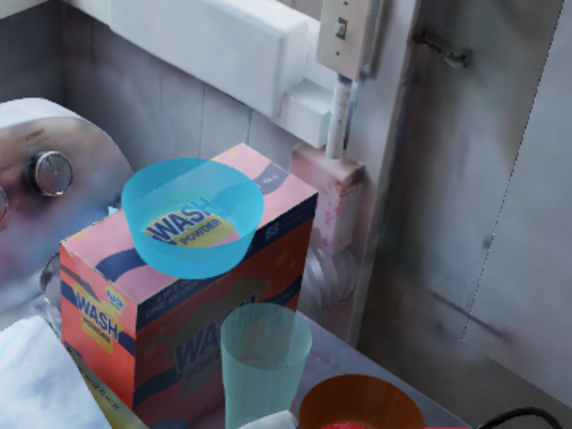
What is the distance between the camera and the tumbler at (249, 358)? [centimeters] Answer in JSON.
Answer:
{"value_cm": 97.7}
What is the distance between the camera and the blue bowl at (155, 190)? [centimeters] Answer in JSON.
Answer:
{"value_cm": 89.3}
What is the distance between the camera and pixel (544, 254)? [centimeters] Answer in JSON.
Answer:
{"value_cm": 108.7}
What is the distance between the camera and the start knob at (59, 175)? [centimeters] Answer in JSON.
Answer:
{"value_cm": 110.2}
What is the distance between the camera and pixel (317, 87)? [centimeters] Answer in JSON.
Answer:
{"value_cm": 117.3}
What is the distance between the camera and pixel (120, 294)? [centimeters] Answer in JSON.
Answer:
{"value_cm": 82.7}
